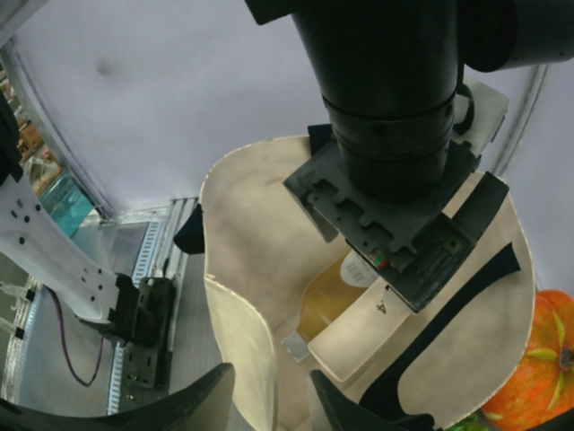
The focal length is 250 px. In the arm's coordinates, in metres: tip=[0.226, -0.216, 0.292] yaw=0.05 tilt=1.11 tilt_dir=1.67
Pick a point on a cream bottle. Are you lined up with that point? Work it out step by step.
Cream bottle: pixel (350, 341)
Spot straight below the gripper: (302, 379)
Gap right in the image: about 0.056 m
Gap up in the image: about 0.032 m
Image right, in the arm's axes = (cos(yaw), sin(yaw)) = (cos(0.05), sin(0.05)) = (0.999, 0.050)
Image up, in the arm's axes = (-sin(yaw), cos(yaw)) = (-0.050, 0.999)
Move = gap right * image right + gap up * image up = 0.056 * (0.999, 0.050) + 0.032 * (-0.050, 0.999) = (0.054, 0.035) m
Target = tip + move = (0.226, -0.216) + (0.054, 0.035) = (0.280, -0.181) m
Distance to move = sqrt(0.054^2 + 0.035^2) = 0.064 m
Lined up (within 0.02 m)? 0.064 >= 0.02, so no
